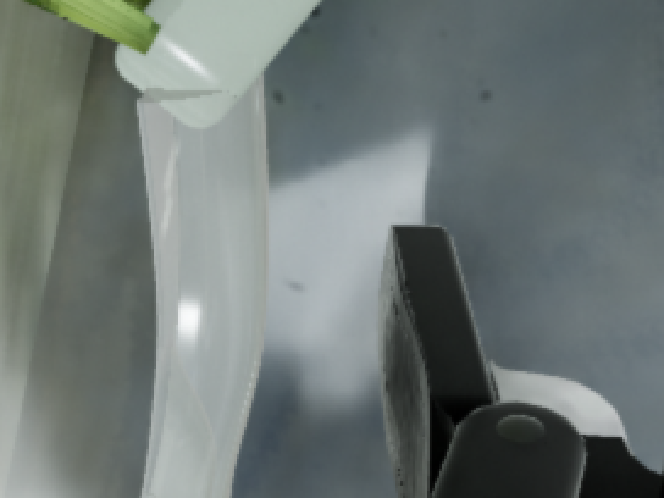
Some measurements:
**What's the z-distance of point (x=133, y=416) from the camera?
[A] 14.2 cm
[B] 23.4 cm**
[B] 23.4 cm

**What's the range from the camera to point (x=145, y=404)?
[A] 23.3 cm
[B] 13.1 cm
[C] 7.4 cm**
[A] 23.3 cm

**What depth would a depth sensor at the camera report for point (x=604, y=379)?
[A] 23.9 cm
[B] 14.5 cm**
[A] 23.9 cm

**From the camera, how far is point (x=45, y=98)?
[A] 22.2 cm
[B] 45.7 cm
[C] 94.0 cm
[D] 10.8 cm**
[A] 22.2 cm

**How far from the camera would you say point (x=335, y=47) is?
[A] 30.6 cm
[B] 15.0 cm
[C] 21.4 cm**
[C] 21.4 cm

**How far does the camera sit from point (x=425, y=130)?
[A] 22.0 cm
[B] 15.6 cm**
[A] 22.0 cm

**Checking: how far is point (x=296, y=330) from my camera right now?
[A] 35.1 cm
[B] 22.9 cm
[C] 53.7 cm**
[B] 22.9 cm

